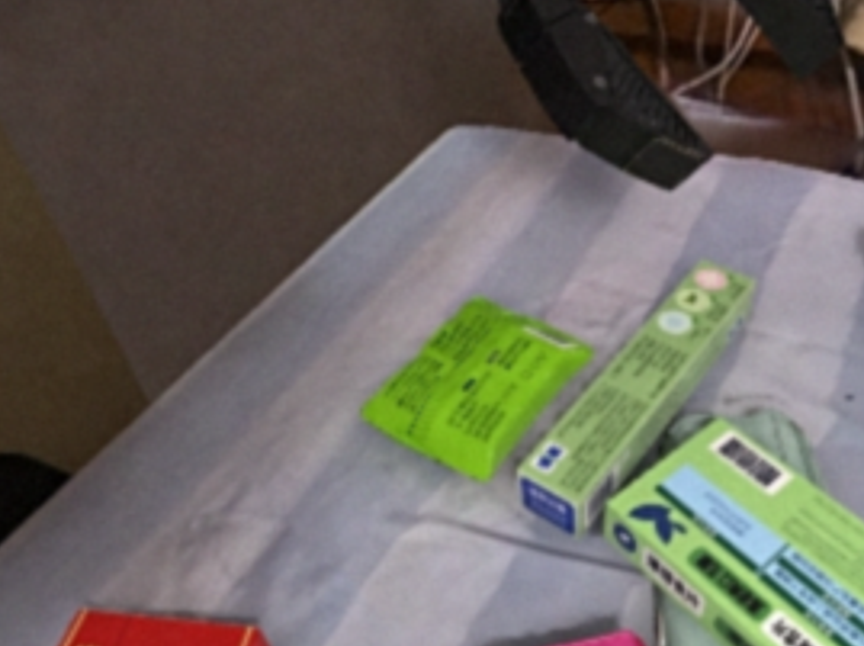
Operator: the long green carton at (x=724, y=300) how wide
Robot: 4.5 cm
Operator: What width must the gripper clear to close on the green plastic packet at (x=489, y=364)?
Robot: 7.6 cm
Operator: Depth to the green plastic packet at (x=489, y=364), please.
Robot: 45.1 cm
Operator: Which of the green flat medicine box at (x=721, y=499) and the long green carton at (x=724, y=300) is at the greater distance from the camera?
Robot: the long green carton
